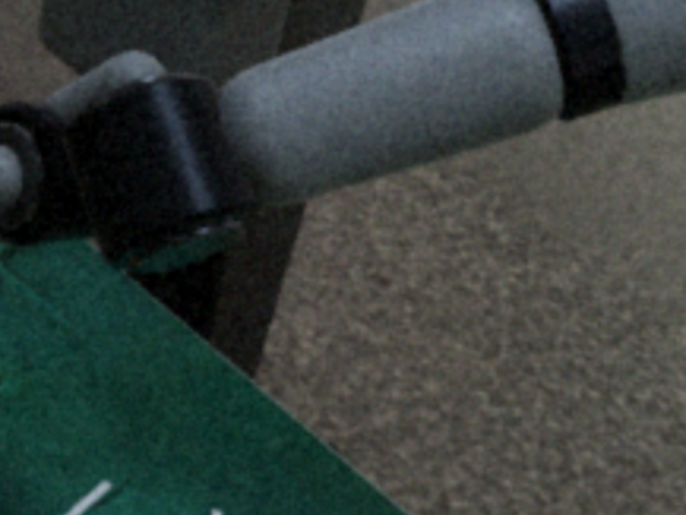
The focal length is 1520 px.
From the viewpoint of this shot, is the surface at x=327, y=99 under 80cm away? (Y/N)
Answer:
Y
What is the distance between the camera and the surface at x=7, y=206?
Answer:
about 58.8cm
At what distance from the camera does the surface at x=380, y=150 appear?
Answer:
about 55.9cm
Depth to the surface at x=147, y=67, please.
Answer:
about 56.6cm
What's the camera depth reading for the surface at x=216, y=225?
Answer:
about 54.9cm
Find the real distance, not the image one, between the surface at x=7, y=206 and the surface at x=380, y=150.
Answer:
about 14.9cm
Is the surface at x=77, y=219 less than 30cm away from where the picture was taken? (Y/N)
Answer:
N
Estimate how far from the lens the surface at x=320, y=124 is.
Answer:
about 55.0cm
